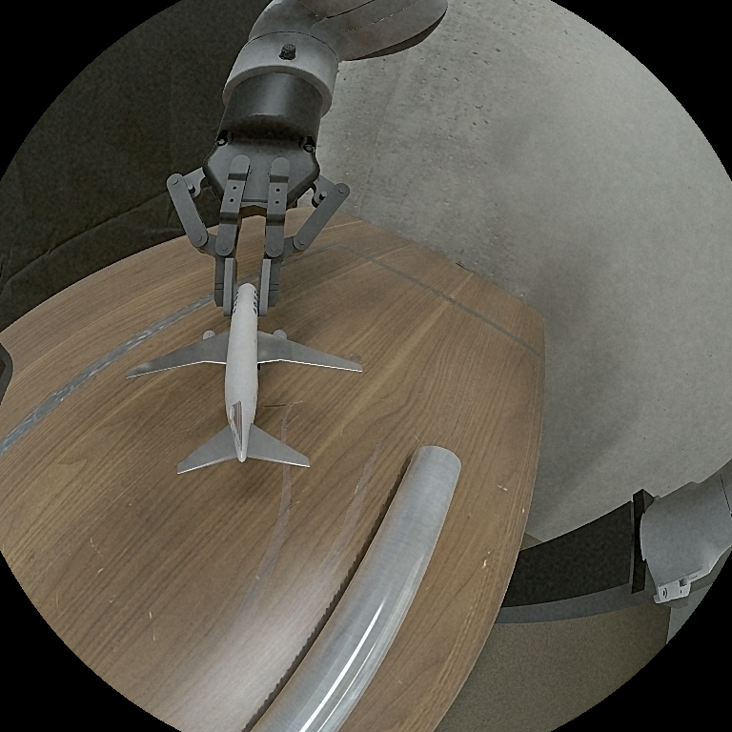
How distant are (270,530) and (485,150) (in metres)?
0.774

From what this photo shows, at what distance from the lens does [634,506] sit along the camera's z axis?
256 millimetres

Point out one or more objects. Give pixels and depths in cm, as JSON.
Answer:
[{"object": "whitish-grey tube", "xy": [318, 577], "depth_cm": 14.4}, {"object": "toy aeroplane", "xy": [242, 386], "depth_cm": 11.8}]

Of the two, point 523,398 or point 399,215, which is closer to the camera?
point 523,398

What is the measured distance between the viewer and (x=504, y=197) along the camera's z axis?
521 millimetres

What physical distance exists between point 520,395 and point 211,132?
0.761 meters

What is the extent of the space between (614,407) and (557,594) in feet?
1.898

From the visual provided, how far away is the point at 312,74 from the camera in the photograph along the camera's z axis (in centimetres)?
11.6

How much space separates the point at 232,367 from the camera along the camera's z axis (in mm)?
125

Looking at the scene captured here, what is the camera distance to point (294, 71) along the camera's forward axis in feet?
0.365

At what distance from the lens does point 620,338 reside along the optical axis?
514mm

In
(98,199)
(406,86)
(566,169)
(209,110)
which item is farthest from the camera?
(406,86)

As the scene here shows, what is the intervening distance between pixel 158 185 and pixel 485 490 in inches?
28.27

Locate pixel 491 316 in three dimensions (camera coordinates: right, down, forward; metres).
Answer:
(0.245, -0.096, 0.509)

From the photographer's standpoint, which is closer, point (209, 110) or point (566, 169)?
point (209, 110)

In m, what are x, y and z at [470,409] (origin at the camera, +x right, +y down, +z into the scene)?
(0.125, 0.052, 0.319)

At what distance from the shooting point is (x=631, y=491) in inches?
25.52

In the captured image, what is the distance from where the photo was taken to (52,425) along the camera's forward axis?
15.4cm
